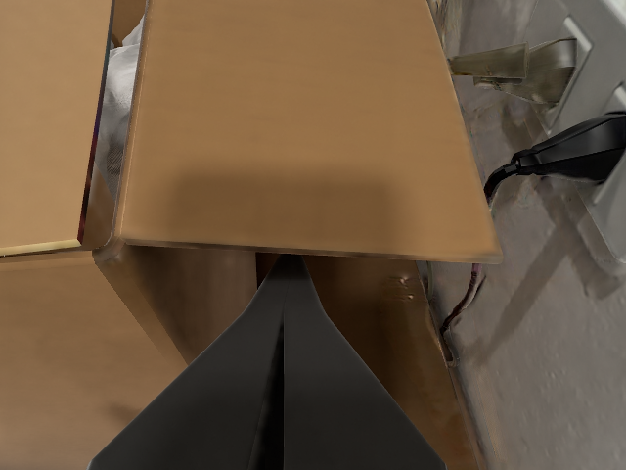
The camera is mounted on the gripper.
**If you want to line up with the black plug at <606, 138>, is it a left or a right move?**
right

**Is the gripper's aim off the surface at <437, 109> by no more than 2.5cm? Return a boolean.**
false

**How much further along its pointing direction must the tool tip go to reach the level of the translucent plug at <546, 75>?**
approximately 10.5cm

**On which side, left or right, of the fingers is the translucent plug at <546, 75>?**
right

